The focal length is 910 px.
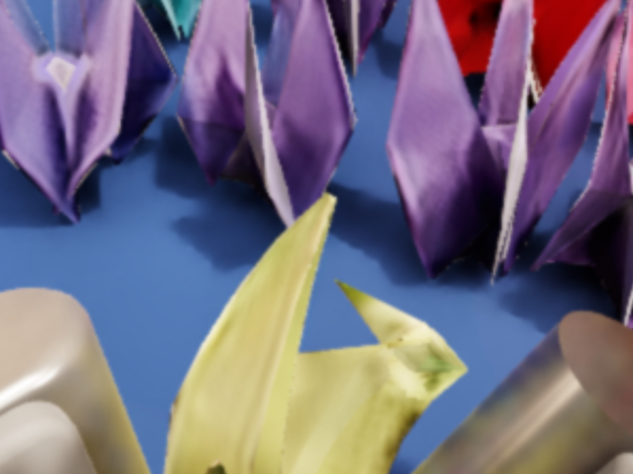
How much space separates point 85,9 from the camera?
6.96 inches

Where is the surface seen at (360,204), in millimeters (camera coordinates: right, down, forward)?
(10, -8, 207)

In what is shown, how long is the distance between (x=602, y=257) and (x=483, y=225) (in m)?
0.025

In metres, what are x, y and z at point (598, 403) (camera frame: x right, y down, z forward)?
(0.019, 0.011, 0.063)

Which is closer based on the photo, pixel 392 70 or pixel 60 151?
pixel 60 151

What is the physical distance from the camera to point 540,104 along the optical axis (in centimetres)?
17.2

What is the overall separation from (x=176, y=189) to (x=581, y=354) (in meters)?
0.150

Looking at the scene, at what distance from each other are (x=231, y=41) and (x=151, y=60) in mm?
25

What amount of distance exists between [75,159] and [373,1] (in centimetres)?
8.1

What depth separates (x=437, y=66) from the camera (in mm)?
160

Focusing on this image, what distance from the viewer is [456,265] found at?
0.199 metres

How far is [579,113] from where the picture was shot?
16.7 cm

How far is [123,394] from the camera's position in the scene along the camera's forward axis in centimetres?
17.6

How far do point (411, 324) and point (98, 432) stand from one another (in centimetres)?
2.7

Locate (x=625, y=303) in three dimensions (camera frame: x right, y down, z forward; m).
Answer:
(0.060, 0.013, 0.181)

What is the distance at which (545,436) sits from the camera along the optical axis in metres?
0.065

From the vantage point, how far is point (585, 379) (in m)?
0.064

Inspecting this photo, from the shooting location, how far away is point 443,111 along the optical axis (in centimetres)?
16.5

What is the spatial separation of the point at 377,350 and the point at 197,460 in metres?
0.025
